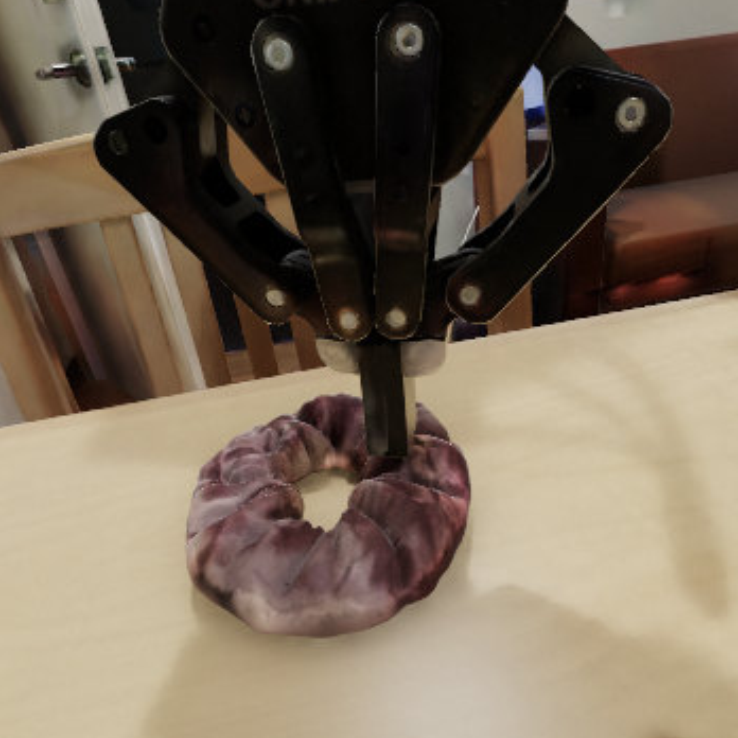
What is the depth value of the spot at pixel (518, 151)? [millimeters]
518

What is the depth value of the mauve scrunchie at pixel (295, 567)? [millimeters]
162

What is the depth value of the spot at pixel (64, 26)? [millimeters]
1227

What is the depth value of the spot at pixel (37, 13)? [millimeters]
1305

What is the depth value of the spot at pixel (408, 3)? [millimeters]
115

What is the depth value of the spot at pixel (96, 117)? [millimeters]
1290

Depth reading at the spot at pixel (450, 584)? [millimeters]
164

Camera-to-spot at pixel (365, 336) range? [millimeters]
152

